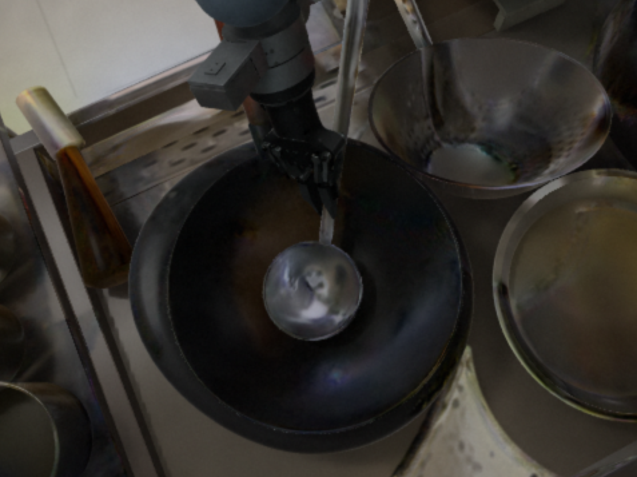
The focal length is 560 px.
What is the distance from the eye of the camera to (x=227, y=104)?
0.470m

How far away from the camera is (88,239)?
721 mm

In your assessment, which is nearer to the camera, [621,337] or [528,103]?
[621,337]

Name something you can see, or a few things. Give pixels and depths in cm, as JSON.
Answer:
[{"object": "brown utensil", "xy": [98, 239], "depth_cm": 72.0}, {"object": "steel ladle", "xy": [306, 307], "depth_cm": 70.3}, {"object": "steel strainer", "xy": [512, 104], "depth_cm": 81.3}]

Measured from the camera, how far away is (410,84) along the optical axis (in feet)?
2.649

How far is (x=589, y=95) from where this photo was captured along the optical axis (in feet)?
2.368

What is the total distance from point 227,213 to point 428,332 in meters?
0.284

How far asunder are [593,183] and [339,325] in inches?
15.31

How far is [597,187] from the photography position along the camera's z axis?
2.453 feet

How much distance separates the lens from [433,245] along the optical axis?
26.14 inches

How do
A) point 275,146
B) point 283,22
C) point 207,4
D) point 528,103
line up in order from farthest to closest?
point 528,103
point 275,146
point 283,22
point 207,4

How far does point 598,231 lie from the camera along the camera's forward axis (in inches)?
29.78

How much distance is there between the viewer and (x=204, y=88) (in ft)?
1.538

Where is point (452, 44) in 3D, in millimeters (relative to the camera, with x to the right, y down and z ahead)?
(192, -278, 808)

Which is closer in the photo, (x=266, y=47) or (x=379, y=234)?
(x=266, y=47)

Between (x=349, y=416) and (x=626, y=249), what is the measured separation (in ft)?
1.449

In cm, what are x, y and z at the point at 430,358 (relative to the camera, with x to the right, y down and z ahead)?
(12.3, 13.2, 61.6)

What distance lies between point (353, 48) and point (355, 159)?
0.428 feet
